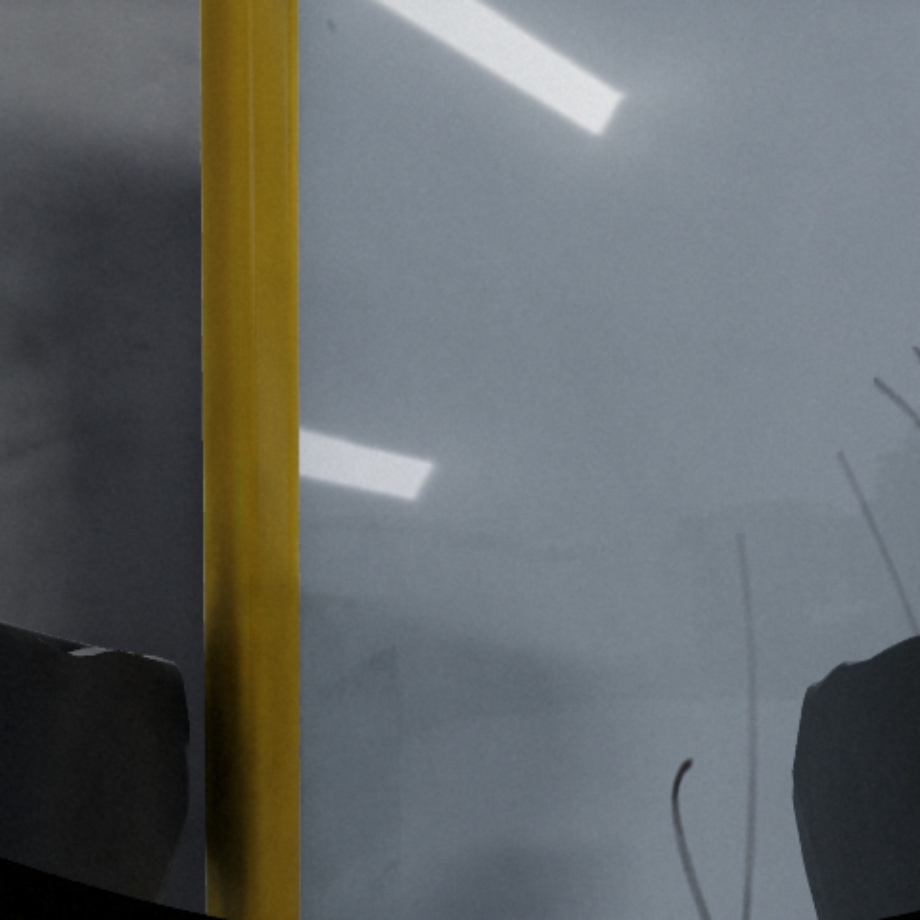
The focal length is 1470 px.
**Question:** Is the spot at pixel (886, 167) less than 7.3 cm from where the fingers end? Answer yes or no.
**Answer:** No

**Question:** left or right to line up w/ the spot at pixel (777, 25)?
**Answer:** right

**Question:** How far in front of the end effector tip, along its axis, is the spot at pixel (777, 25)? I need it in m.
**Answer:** 0.074

